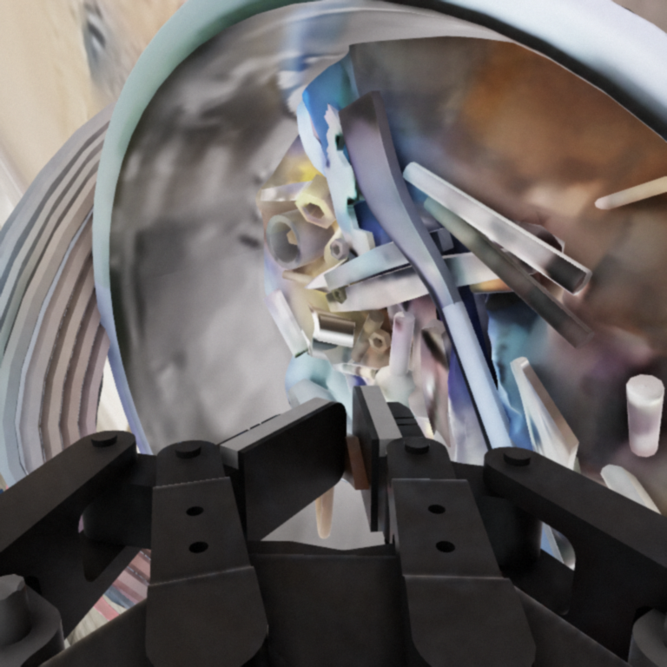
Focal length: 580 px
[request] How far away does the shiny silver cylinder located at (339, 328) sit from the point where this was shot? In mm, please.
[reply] ~301 mm.
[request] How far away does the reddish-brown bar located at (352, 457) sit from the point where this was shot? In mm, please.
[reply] ~135 mm.
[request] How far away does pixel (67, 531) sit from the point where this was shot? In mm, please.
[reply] ~98 mm.
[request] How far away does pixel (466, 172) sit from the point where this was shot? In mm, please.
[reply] ~183 mm.
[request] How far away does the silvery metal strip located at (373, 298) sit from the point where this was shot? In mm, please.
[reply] ~260 mm.
